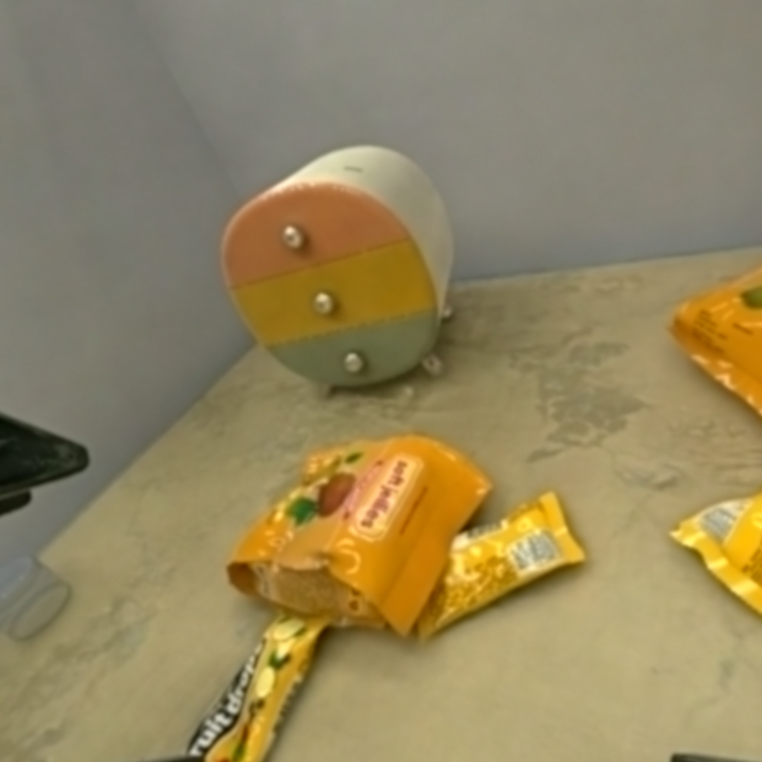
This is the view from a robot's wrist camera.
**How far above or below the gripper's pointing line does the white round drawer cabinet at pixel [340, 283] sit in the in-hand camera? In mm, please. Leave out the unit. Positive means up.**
+86

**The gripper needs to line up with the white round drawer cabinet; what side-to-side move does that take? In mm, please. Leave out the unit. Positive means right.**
-99

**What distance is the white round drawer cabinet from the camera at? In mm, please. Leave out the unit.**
504

